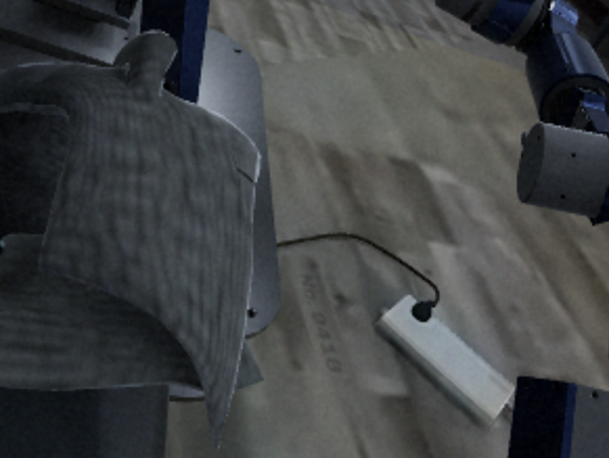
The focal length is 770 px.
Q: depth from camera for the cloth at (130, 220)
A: Approximately 16.6 centimetres.
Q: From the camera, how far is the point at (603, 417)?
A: Approximately 42.6 centimetres.
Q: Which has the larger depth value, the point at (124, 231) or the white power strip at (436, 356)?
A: The white power strip at (436, 356).
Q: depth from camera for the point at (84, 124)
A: Approximately 18.1 centimetres.
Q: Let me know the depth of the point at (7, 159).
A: Approximately 24.1 centimetres.
